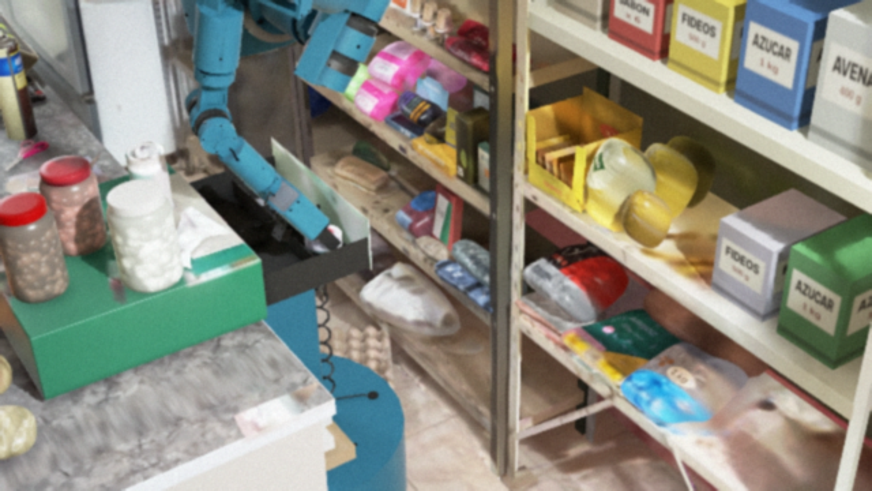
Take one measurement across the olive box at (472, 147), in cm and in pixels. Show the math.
Real span ≈ 17.5 cm
Edges: (472, 109), (472, 184)
Span in the image = 184 - 109 = 75 px
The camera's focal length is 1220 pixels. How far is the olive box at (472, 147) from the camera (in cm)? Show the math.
Distance = focal length × real span / span in the image = 1220 × 17.5 / 75 = 284.7 cm
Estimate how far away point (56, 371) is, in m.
1.789
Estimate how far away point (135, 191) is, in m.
1.790
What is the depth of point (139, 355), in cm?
185.7
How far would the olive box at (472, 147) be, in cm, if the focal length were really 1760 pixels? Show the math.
Distance = focal length × real span / span in the image = 1760 × 17.5 / 75 = 410.7 cm
